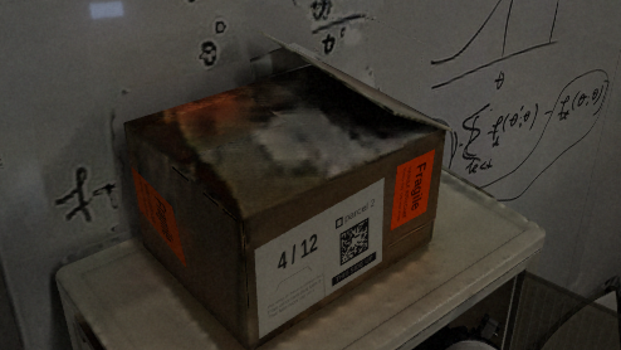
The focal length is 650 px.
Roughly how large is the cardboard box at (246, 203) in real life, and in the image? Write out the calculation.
True size ≈ 30.2 cm
Edges: (160, 263), (397, 100)
Size in the image = √((397 - 160)² + (263 - 100)²) = 288 px
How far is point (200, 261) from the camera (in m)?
0.619
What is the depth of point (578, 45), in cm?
128.9
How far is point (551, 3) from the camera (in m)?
1.165
